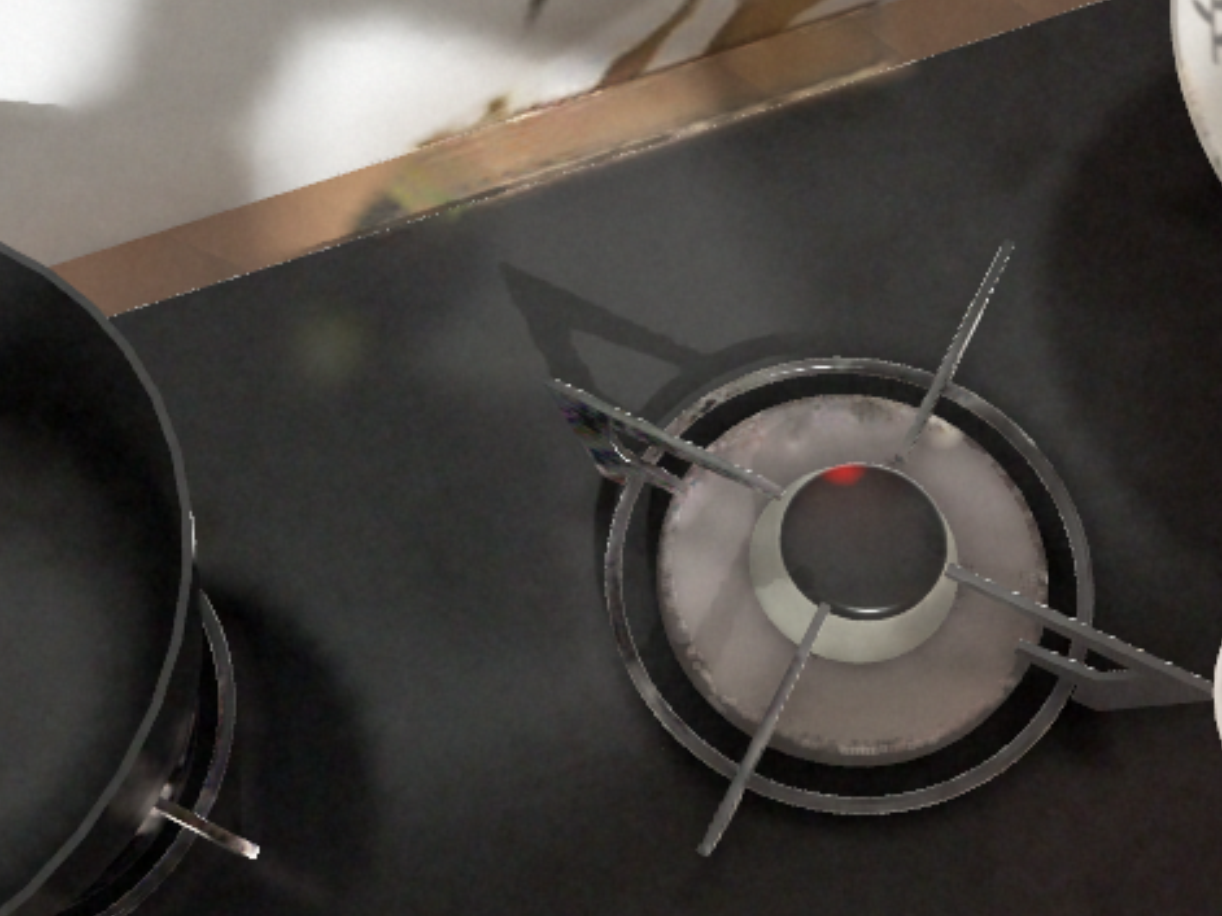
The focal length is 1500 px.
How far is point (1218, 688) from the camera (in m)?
0.320
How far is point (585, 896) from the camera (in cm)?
43.8
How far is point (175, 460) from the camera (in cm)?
34.5
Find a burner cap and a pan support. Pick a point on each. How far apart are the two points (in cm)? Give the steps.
Burner cap: at (888, 543), depth ≈ 42.7 cm
Pan support: at (600, 416), depth ≈ 43.9 cm
Difference across the image ≈ 8.9 cm
Depth difference = 43.9 - 42.7 = 1.2 cm
Total distance = √(difference across the image² + depth difference²) = √(8.9² + 1.2²) = 9.0 cm
